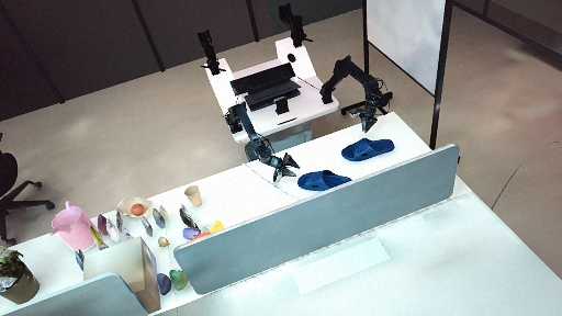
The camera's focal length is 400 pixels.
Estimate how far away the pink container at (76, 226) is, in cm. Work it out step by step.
Actual size ≈ 16.6 cm
Opposite edges: (64, 243), (86, 214)
Size in pixels = √((86 - 64)² + (243 - 214)²) = 36 px
Depth = focal length · actual size / size in pixels = 400 · 16.6 / 36 = 184.4 cm
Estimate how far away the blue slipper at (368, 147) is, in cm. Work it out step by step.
Actual size ≈ 27.8 cm
Opposite edges: (342, 156), (390, 140)
Size in pixels = √((390 - 342)² + (156 - 140)²) = 51 px
Depth = focal length · actual size / size in pixels = 400 · 27.8 / 51 = 218.0 cm
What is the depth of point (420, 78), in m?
2.61
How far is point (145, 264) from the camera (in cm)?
168.3
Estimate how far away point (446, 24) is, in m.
2.17
